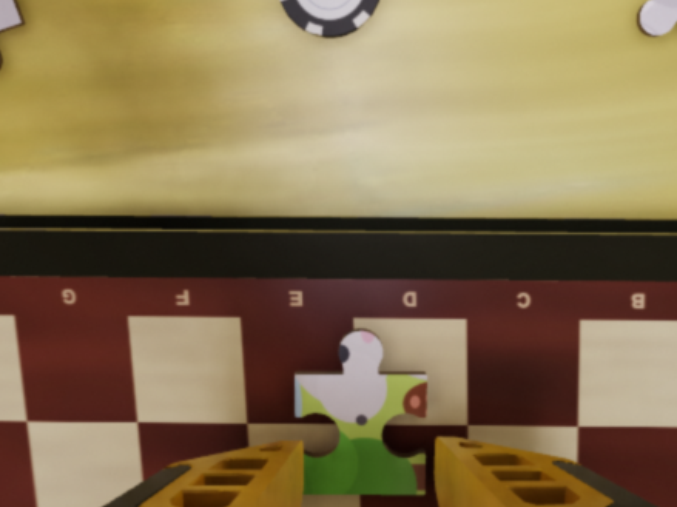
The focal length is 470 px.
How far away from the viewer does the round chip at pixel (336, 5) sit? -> 17.1 cm.
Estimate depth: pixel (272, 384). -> 15.8 cm.
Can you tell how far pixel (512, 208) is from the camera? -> 18.7 cm.
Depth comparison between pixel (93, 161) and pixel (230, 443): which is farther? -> Pixel (93, 161).
